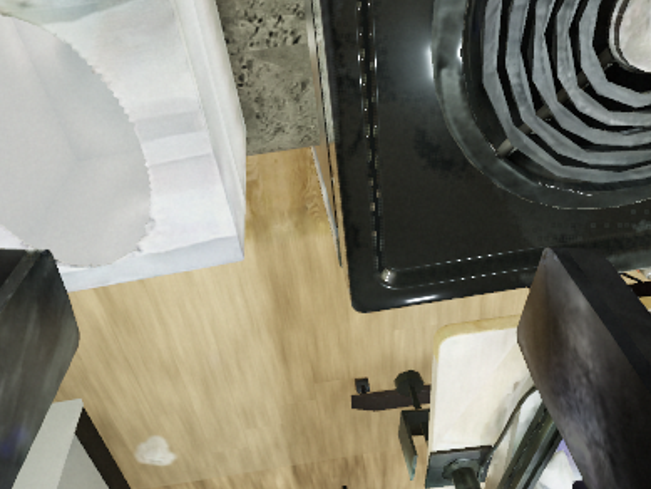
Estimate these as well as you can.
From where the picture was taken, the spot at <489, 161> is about 0.27 m away.
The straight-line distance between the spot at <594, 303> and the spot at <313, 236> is 1.37 m.
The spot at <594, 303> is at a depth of 0.07 m.
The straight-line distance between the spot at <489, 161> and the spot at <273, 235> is 1.16 m.
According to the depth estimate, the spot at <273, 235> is 1.41 m from the camera.
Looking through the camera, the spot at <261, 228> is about 1.39 m away.
